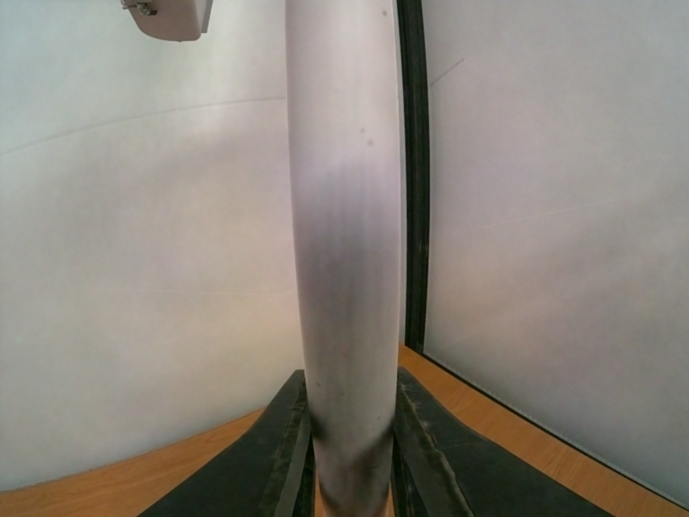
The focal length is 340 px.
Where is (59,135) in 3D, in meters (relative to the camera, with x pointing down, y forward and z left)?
(-0.134, 0.264, 0.312)

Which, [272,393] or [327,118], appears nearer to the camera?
[327,118]

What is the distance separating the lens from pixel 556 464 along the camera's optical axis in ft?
1.12

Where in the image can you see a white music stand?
(352, 347)

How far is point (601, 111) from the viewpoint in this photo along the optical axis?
11.31 inches

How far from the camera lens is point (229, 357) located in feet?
1.54

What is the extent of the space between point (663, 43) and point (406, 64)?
38.4 centimetres

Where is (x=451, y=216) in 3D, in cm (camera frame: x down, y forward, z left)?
(-6.9, 53.9, -17.5)

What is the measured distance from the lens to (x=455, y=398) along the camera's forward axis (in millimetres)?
496

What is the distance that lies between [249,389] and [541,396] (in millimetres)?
472

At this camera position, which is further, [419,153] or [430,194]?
[430,194]

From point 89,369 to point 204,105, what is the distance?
1.218 feet

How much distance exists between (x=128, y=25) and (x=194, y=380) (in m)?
0.48

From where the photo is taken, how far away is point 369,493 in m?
0.07

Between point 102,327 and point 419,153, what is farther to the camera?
point 419,153

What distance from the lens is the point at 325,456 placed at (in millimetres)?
65

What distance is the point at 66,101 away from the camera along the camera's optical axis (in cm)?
25.7

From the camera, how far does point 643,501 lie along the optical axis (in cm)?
23.7
